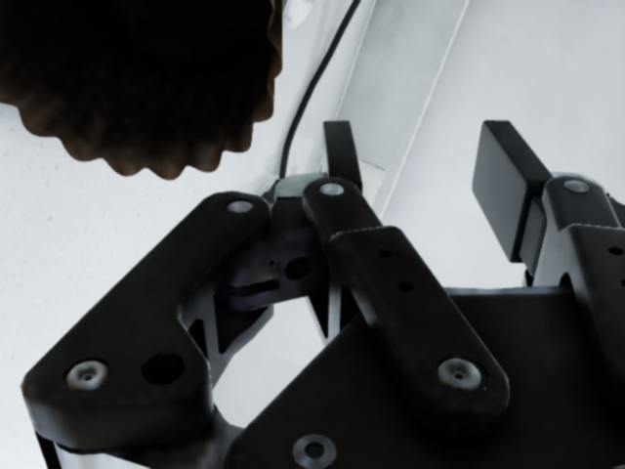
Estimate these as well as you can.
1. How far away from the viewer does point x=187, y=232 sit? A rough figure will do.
11 cm.
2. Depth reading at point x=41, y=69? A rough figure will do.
25 cm.
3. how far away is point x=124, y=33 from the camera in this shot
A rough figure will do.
28 cm.
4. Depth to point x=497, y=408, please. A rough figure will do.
7 cm.
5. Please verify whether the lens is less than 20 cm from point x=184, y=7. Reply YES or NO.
NO.
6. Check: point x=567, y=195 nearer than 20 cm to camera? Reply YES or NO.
YES.
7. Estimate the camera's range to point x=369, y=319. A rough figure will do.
9 cm.
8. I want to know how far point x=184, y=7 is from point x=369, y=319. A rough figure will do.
21 cm.
